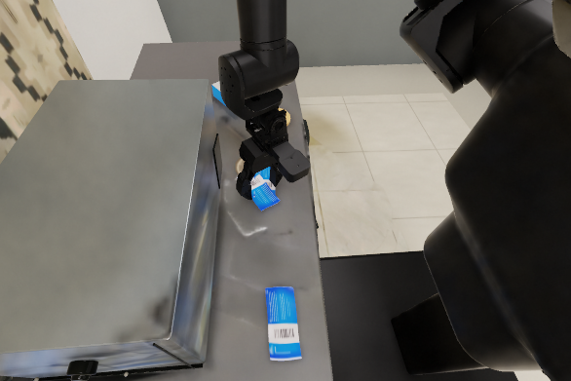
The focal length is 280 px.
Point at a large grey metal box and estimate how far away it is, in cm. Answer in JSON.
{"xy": [28, 273], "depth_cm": 33.5}
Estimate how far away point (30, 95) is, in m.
0.639
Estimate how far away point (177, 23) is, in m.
2.055
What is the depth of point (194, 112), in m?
0.516
